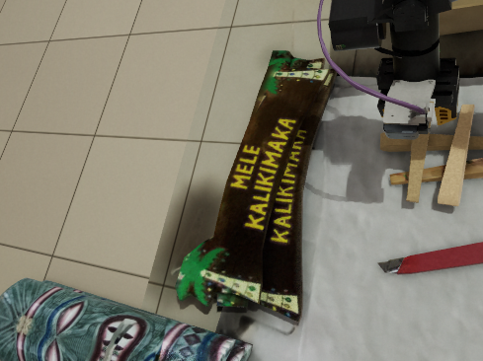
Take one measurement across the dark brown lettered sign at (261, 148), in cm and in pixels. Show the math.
Real size ≈ 46.8 cm
Edges: (217, 293), (287, 64)
Size in the image = √((287 - 217)² + (293 - 64)²) = 239 px
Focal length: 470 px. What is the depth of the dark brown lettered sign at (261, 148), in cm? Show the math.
Depth = focal length × real size / size in the image = 470 × 46.8 / 239 = 92.0 cm
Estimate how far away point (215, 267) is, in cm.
81.1
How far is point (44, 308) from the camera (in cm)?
88.5
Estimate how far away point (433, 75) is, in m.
0.614
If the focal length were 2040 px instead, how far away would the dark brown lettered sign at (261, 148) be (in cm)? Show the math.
Depth = focal length × real size / size in the image = 2040 × 46.8 / 239 = 399.5 cm
